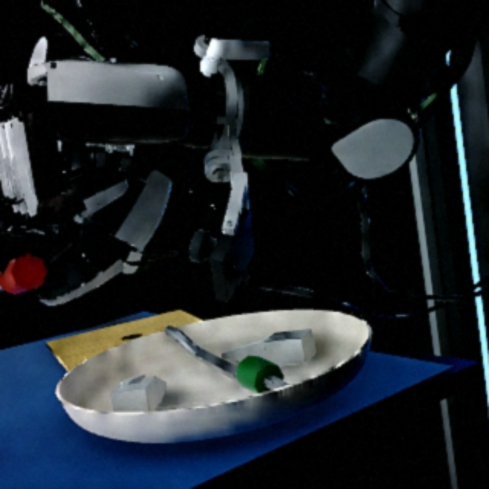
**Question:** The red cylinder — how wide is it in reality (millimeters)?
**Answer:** 20 mm

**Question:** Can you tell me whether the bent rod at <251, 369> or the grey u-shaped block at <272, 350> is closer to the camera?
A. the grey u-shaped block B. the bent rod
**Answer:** B

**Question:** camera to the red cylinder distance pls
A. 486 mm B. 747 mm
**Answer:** A

